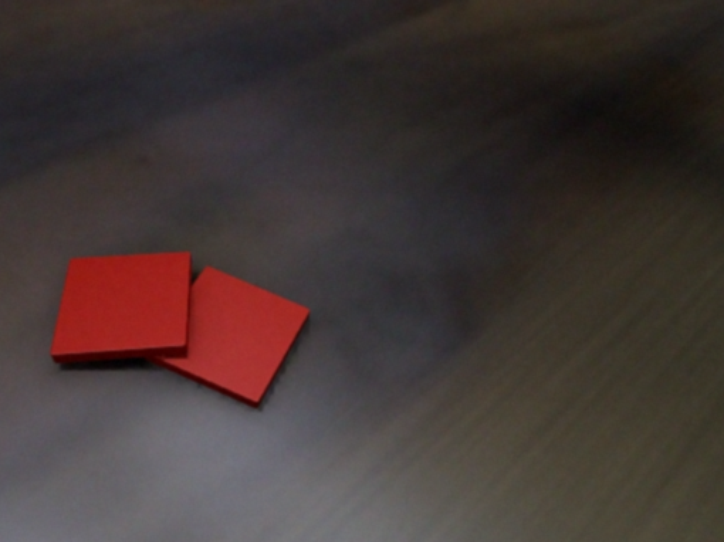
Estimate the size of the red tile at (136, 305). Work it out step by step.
Real size ≈ 2.6 cm
Opposite edges: (59, 310), (190, 303)
Size in the image = √((190 - 59)² + (310 - 303)²) = 131 px
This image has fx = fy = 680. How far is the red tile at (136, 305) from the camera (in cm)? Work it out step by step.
Distance = focal length × real size / size in the image = 680 × 2.6 / 131 = 13.5 cm
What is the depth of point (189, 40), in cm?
20.8
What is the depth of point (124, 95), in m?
0.187
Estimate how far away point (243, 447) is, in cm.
13.1
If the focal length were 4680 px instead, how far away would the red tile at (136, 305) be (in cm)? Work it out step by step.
Distance = focal length × real size / size in the image = 4680 × 2.6 / 131 = 92.9 cm
